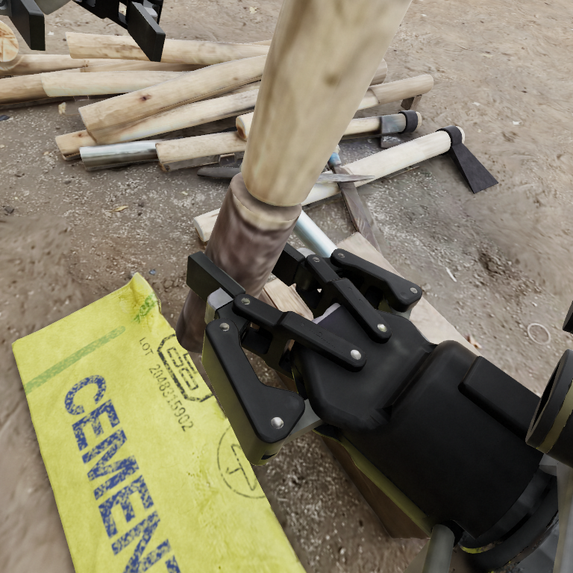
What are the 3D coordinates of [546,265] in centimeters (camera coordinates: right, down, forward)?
(44.9, -3.5, 61.1)

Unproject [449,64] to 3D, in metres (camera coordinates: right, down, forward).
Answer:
(0.459, -0.625, 0.996)

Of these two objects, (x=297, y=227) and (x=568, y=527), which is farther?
(x=297, y=227)

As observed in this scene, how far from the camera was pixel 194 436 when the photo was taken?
0.378 meters

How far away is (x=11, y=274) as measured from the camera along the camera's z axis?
1.691 ft

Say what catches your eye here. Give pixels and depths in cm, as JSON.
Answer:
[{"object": "wooden tool handle", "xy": [317, 59], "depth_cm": 11.1}, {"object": "wooden stick", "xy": [175, 94], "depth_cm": 63.2}]

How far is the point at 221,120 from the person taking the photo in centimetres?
75.2

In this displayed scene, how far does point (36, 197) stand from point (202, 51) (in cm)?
42.1

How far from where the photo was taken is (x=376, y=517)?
391mm

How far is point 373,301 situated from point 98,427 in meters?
0.339

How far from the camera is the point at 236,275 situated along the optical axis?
18.8cm

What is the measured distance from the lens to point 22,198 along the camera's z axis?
0.595 m

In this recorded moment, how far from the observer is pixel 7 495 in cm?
37.1

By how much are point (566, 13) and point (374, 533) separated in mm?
1828

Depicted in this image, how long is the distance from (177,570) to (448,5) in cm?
168.0

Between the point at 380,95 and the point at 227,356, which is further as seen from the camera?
the point at 380,95

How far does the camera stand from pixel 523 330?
53.4cm

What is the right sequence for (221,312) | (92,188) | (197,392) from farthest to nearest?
(92,188) > (197,392) > (221,312)
